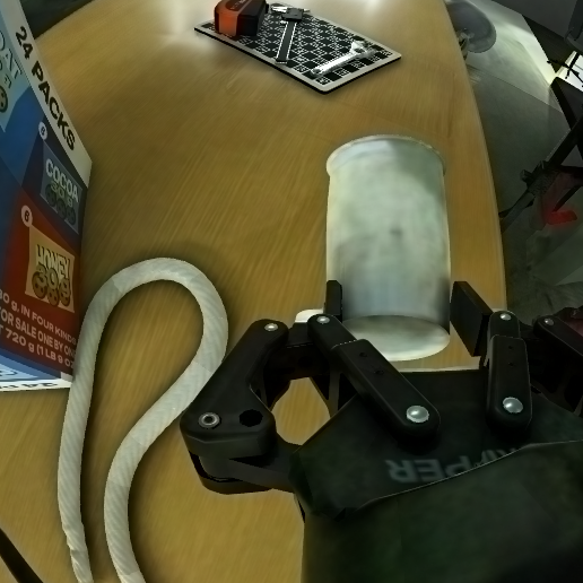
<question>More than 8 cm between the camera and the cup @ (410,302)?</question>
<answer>yes</answer>
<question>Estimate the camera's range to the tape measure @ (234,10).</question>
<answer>39 cm</answer>
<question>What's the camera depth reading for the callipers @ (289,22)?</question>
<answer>45 cm</answer>
